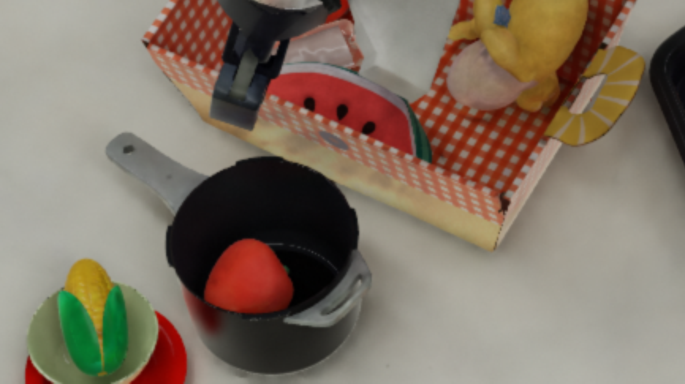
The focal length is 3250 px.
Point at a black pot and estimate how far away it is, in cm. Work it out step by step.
Location: (318, 271)
Endpoints: (174, 271), (338, 188)
Apparent span = √((338 − 174)² + (271 − 188)²) = 184 px
Physical span ≈ 11.3 cm
Depth = focal length × physical span ÷ apparent span = 3250 × 11.3 ÷ 184 = 199.6 cm
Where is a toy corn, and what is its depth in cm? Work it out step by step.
Location: (105, 308)
Endpoints: (85, 257), (100, 375)
Apparent span = √((100 − 85)² + (375 − 257)²) = 119 px
Physical span ≈ 7.5 cm
Depth = focal length × physical span ÷ apparent span = 3250 × 7.5 ÷ 119 = 204.8 cm
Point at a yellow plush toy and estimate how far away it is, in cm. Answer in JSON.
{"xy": [489, 68], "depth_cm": 204.5}
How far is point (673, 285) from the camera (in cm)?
203.9
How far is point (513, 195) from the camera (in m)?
1.965
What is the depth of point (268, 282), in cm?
200.4
